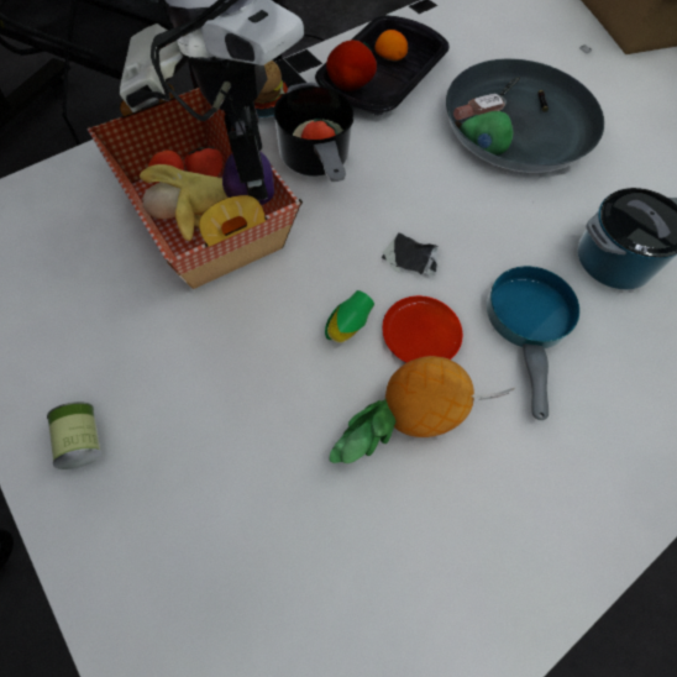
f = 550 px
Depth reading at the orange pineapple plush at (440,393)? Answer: I'd say 58.5 centimetres.
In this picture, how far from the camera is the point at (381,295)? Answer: The depth is 73.1 centimetres.
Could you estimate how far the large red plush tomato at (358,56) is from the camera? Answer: The camera is 84.2 centimetres from the large red plush tomato at (358,56).
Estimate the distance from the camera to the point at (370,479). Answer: Its depth is about 62.0 centimetres.
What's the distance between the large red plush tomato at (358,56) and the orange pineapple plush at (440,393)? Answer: Straight line: 57.1 centimetres.
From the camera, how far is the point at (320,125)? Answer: I'd say 79.1 centimetres.
